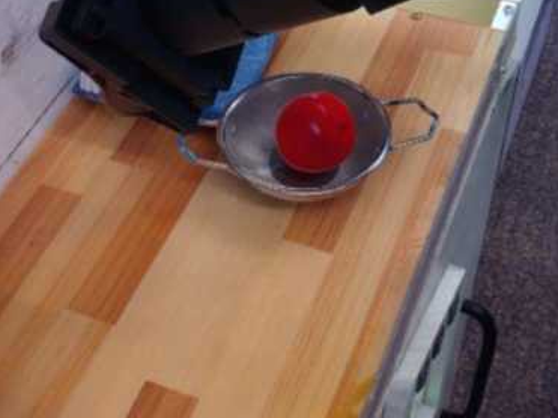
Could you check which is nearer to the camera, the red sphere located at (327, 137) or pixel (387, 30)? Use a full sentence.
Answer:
Checking the red sphere located at (327, 137) against pixel (387, 30), the one with less depth is the red sphere located at (327, 137).
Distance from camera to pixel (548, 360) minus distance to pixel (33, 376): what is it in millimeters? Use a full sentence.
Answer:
The difference in camera distance, pixel (548, 360) minus pixel (33, 376), is 609 millimeters.
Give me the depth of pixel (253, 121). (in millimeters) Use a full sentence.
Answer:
Looking through the camera, pixel (253, 121) is about 582 millimeters away.
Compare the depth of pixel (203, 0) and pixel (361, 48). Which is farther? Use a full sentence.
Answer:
Measured from the camera, the farther of pixel (203, 0) and pixel (361, 48) is pixel (361, 48).
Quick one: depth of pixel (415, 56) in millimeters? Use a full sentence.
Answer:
Seen from the camera, pixel (415, 56) lies at a depth of 636 millimeters.
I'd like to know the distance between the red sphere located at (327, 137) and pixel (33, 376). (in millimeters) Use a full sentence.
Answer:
A straight line from the red sphere located at (327, 137) to pixel (33, 376) would be 198 millimeters long.
